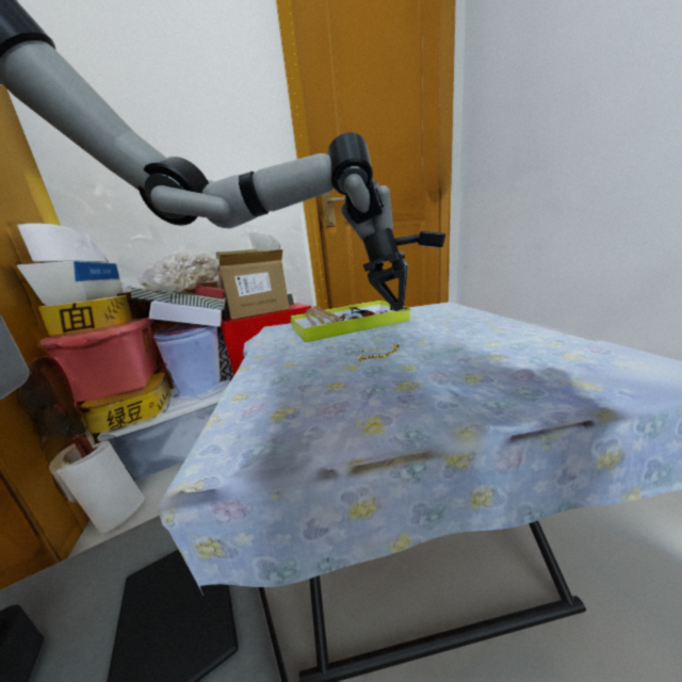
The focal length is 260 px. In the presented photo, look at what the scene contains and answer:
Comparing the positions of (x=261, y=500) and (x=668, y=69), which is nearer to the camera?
(x=261, y=500)

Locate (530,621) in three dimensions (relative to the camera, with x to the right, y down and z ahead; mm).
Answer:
(338, 501, 462)

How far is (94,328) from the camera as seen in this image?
0.781 meters

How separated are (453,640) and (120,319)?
1.152 metres

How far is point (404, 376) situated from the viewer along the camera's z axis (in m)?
0.377

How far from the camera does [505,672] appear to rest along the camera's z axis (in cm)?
42.2

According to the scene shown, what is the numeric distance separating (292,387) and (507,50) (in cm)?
187.8

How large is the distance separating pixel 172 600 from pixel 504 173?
1947mm

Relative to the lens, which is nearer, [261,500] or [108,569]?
[261,500]

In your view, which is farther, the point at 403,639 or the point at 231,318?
the point at 231,318

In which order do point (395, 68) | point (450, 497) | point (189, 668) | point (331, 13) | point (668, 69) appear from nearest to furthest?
point (450, 497), point (189, 668), point (668, 69), point (331, 13), point (395, 68)

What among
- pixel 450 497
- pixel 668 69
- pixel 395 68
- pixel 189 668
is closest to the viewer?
pixel 450 497

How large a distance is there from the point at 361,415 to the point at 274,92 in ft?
4.701

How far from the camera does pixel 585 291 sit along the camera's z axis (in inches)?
45.45

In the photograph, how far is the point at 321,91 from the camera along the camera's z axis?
115.7cm

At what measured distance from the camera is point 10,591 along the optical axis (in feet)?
1.449

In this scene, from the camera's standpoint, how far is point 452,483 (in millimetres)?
244

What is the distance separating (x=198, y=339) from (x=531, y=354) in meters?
0.952

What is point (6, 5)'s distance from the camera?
287 mm

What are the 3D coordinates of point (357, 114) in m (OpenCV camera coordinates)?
(0.079, -1.087, 1.242)

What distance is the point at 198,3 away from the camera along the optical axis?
0.946m

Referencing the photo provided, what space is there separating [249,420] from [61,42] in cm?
143.1

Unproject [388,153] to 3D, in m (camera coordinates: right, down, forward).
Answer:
(0.247, -0.976, 1.350)
